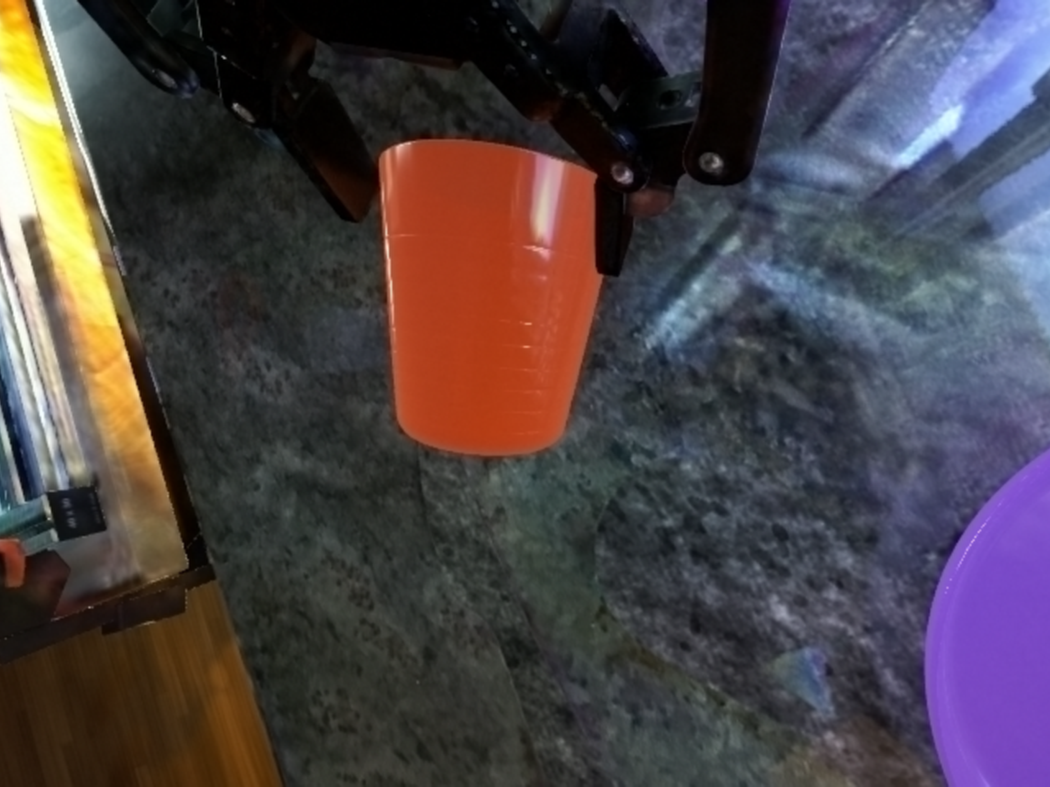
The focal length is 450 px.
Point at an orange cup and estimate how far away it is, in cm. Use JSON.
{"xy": [496, 263], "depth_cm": 11.9}
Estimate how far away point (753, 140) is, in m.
0.082
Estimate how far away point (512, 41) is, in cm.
7.5
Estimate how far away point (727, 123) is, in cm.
8.1
